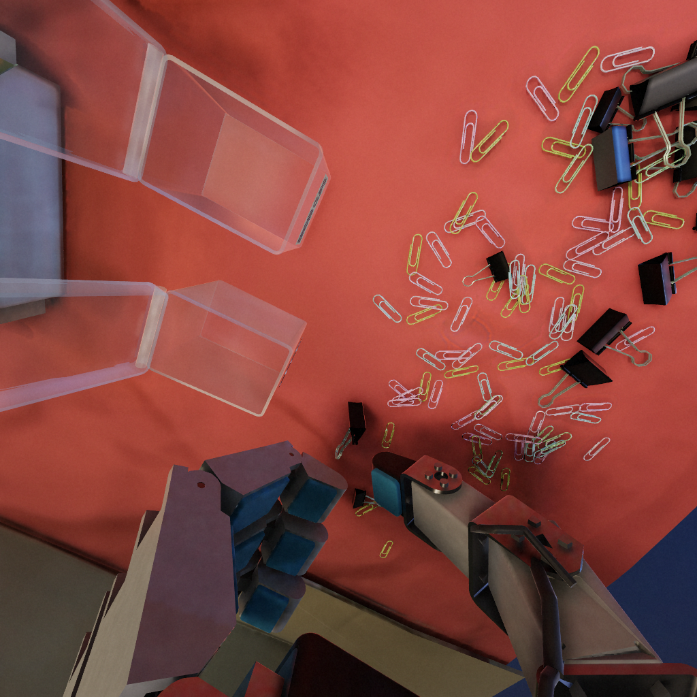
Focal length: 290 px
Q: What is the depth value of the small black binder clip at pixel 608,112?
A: 162 millimeters
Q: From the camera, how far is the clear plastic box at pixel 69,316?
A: 127 millimeters
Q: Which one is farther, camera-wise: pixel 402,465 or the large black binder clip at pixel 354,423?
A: The large black binder clip at pixel 354,423
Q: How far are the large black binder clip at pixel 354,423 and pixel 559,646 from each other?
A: 155 millimeters
